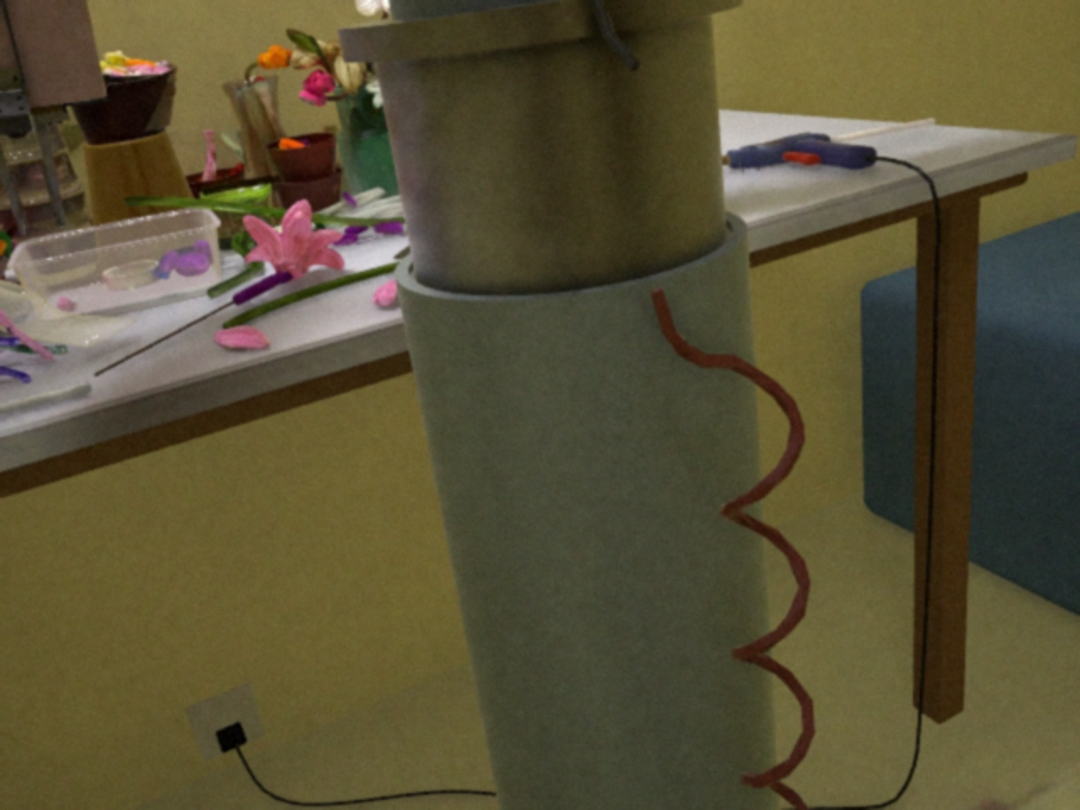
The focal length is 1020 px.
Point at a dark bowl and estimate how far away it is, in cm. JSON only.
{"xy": [127, 107], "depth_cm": 93.5}
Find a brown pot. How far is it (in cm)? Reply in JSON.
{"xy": [311, 156], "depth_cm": 101.8}
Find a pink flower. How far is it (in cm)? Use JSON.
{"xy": [299, 247], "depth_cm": 85.4}
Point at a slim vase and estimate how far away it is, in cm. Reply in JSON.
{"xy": [252, 107], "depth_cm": 104.9}
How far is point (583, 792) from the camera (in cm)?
54.5
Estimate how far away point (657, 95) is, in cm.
42.5
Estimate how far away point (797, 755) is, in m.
0.484
